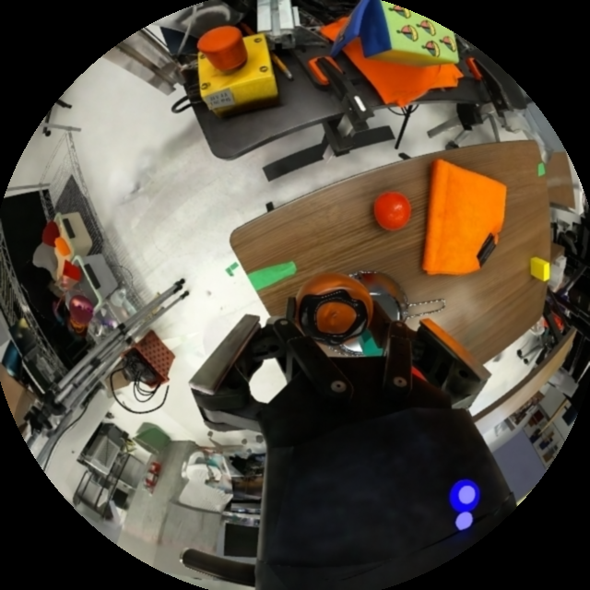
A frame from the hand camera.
point (510, 207) camera depth	200 millimeters
more remote of the orange folded cloth located at (454, 243) and point (289, 379)	The orange folded cloth located at (454, 243)
estimated depth of the yellow emergency stop box located at (227, 69)	106 millimeters
point (389, 189) depth beyond point (370, 390)	137 millimeters
straight-line distance the yellow emergency stop box located at (227, 69) to the orange folded cloth located at (454, 243)	323 millimeters
point (249, 125) depth (from camera)	181 millimeters
point (508, 271) observed depth	245 millimeters
point (287, 280) distance to camera	262 millimeters
